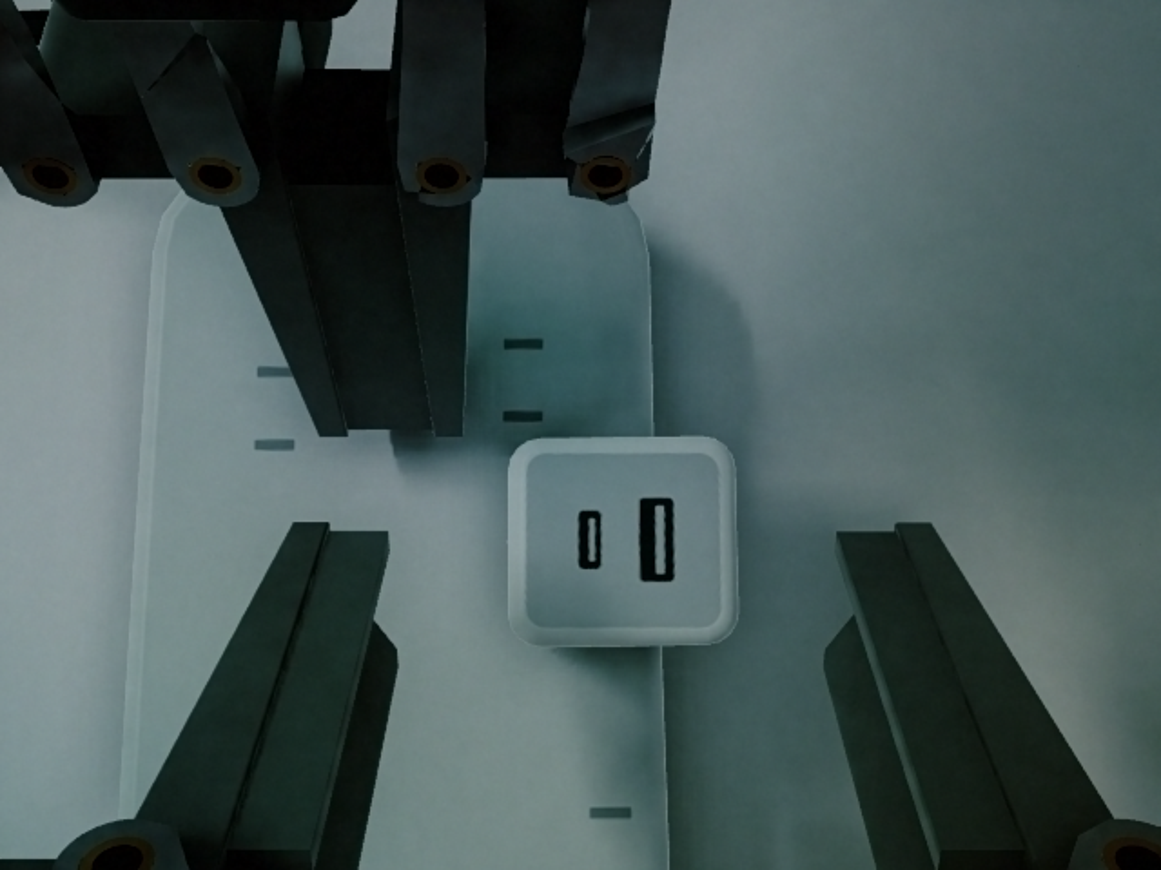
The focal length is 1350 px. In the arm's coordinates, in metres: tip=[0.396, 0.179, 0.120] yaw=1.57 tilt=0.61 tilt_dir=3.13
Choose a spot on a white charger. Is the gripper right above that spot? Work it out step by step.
White charger: pixel (588, 557)
Going straight down, the gripper lands at: (606, 586)
Offset right in the image ≈ -0.003 m
Offset up in the image ≈ 0.005 m
Image right, in the arm's axes = (cos(yaw), sin(yaw)) = (cos(1.57), sin(1.57)) = (0.001, 1.000)
Image up, in the arm's axes = (-sin(yaw), cos(yaw)) = (-1.000, 0.001)
Move = offset right × image right + offset up × image up = -0.003 × (0.001, 1.000) + 0.005 × (-1.000, 0.001) = (-0.005, -0.003) m
Goal = tip + move = (0.396, 0.179) + (-0.005, -0.003) = (0.391, 0.176) m
Distance to move = √((-0.005)² + (-0.003)²) = 0.006 m
Lined up (within 0.02 m)? 0.006 < 0.02, so yes
